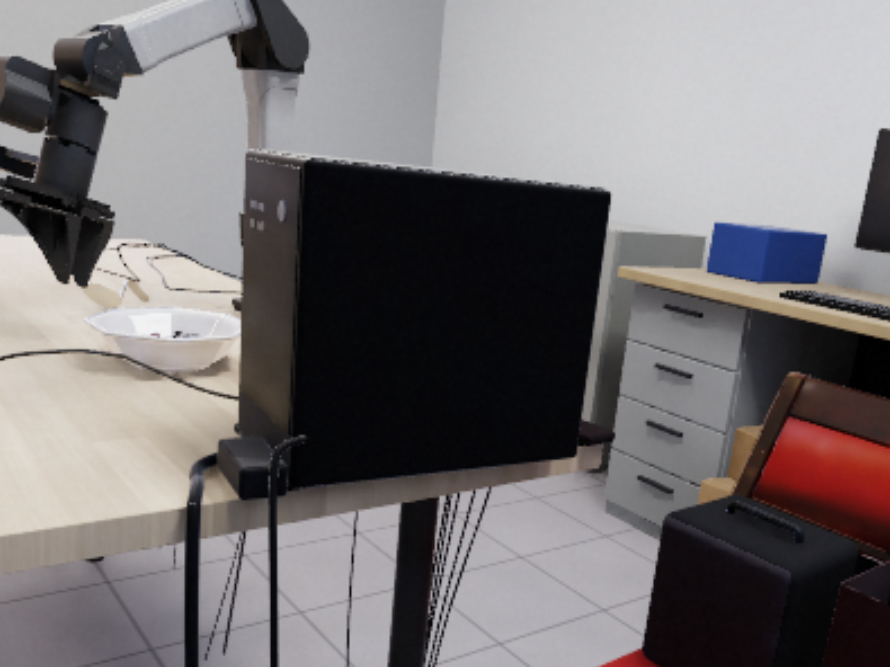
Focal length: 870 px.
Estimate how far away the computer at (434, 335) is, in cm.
75.1
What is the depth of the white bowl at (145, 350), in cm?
92.3
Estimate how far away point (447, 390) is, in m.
0.716
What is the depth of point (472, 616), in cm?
200.9
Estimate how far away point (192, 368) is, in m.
0.970
